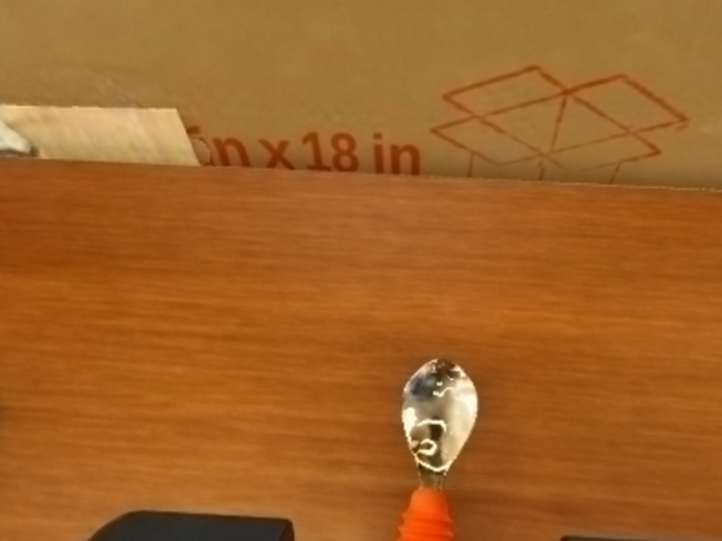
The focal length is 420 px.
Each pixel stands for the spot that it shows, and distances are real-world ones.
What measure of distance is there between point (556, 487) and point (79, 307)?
0.27 meters

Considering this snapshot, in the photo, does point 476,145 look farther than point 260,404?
Yes

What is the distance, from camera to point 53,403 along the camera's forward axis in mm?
233

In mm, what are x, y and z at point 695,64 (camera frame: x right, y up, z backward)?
(191, 115, -222)

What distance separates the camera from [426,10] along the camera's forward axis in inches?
9.26

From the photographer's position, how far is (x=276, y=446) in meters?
0.20

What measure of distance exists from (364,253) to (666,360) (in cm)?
17.9

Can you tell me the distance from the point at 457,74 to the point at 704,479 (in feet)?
0.83

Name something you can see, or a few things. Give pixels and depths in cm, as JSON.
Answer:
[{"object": "spoon", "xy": [439, 434], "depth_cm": 14.6}]

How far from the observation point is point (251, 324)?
0.794 ft

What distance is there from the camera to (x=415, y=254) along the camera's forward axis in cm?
25.2

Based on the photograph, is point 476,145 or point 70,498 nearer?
point 70,498

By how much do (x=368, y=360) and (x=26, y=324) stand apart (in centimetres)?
19.4

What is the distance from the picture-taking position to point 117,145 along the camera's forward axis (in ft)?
1.09

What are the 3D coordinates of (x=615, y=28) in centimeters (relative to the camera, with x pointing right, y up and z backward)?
(14.0, 13.0, -22.0)

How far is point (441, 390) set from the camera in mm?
154

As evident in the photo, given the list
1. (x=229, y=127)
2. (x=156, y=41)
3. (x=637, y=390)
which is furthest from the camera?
(x=229, y=127)

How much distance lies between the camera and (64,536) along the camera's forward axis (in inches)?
7.78
